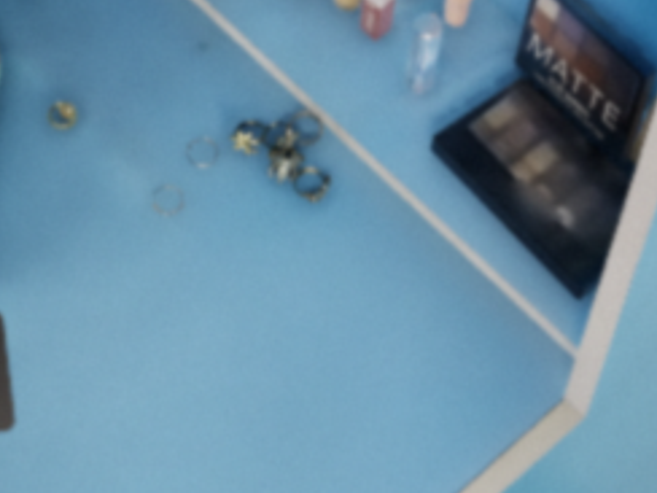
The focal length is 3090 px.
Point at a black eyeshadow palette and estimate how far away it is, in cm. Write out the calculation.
Location: (537, 192)
Edge pixels: (503, 223), (588, 140)
Size in pixels = sqrt((588 - 503)**2 + (223 - 140)**2) = 119 px
Actual size ~ 7.5 cm
Depth = focal length * actual size / size in pixels = 3090 * 7.5 / 119 = 194.7 cm
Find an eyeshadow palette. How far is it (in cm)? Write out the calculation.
Location: (588, 79)
Edge pixels: (527, 10), (640, 119)
Size in pixels = sqrt((640 - 527)**2 + (119 - 10)**2) = 157 px
Actual size ~ 9.5 cm
Depth = focal length * actual size / size in pixels = 3090 * 9.5 / 157 = 187.0 cm
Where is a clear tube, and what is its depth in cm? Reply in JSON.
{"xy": [429, 25], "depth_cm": 184.8}
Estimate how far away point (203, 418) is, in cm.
183.0
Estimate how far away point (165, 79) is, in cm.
194.2
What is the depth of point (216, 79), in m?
1.940
